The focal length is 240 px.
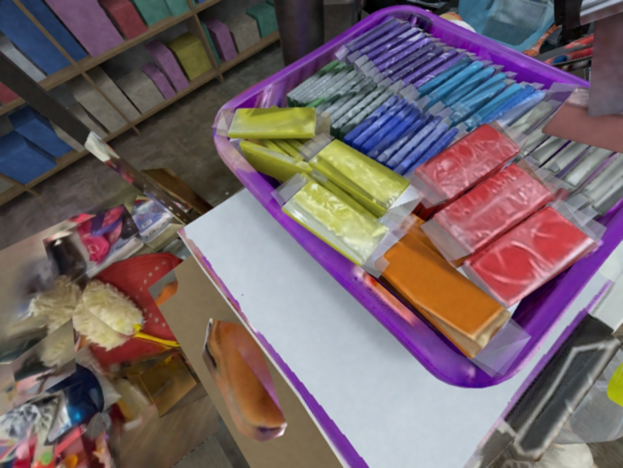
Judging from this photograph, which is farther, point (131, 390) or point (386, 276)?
point (131, 390)

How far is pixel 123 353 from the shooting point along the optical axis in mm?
781

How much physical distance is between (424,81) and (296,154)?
137 millimetres

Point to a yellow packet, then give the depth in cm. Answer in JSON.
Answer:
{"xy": [307, 119], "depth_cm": 19.2}

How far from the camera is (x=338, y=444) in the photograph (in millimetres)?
171

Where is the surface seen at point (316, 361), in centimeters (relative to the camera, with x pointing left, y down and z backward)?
(-0.4, 10.2, -19.3)

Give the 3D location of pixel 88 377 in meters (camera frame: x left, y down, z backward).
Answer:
(0.686, 0.441, -0.746)

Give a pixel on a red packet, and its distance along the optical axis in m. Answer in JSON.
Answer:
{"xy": [552, 241], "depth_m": 0.141}

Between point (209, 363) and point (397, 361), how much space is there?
164mm

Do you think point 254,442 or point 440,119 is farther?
point 254,442

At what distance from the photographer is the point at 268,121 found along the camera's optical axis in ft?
0.635

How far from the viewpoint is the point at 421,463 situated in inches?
6.43

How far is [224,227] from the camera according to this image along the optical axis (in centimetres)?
24.9

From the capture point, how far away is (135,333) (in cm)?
80.7

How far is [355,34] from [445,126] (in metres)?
0.146

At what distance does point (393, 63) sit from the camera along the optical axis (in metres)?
0.232

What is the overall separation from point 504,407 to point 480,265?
0.378ft

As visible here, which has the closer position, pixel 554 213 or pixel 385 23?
pixel 554 213

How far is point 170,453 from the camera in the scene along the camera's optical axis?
2.704ft

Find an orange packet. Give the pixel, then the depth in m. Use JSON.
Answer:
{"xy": [414, 266], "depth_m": 0.144}
